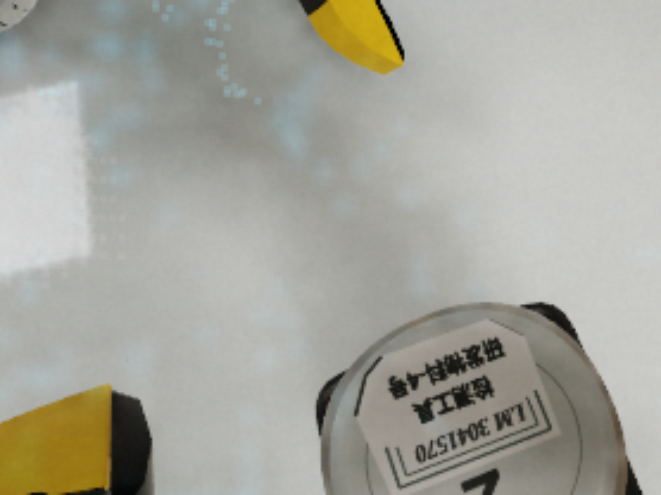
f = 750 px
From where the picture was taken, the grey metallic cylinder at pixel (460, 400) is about 122 millimetres away.
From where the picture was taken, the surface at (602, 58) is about 353 millimetres away.
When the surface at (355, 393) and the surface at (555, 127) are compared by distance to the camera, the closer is the surface at (355, 393).
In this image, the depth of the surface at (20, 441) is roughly 98 millimetres.
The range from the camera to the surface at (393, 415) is 123 millimetres.
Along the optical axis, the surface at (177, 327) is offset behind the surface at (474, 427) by 245 millimetres.
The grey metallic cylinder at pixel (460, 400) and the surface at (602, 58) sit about 285 millimetres from each other.
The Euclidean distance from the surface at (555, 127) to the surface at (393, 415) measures 261 millimetres.
